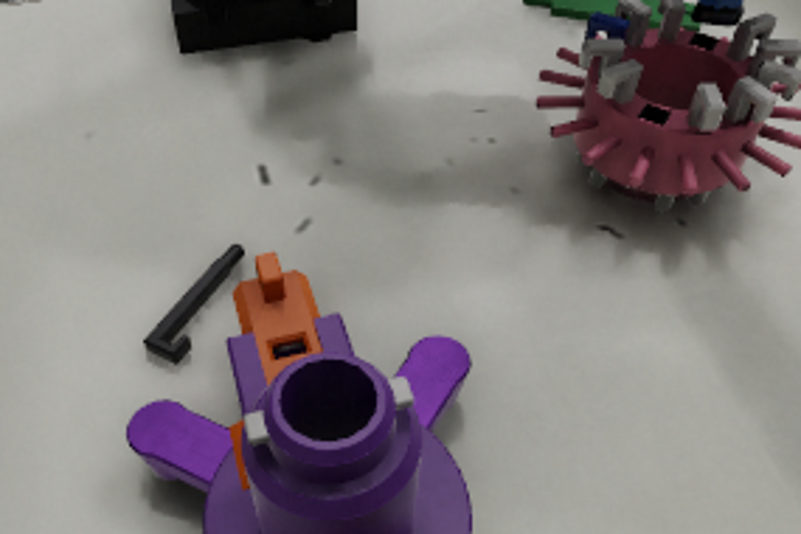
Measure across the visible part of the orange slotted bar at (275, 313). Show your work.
Real span ≈ 2.9 cm
Edge pixels: (241, 330), (313, 295)
Apparent span = √((313 - 241)² + (330 - 295)²) = 80 px
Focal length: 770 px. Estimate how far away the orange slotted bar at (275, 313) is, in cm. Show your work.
Depth = focal length × real span / apparent span = 770 × 2.9 / 80 = 27.9 cm
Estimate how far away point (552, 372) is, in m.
0.290
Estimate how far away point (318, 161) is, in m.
0.369
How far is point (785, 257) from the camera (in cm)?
32.1
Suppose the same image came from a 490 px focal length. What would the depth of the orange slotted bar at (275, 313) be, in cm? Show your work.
Depth = focal length × real span / apparent span = 490 × 2.9 / 80 = 17.8 cm
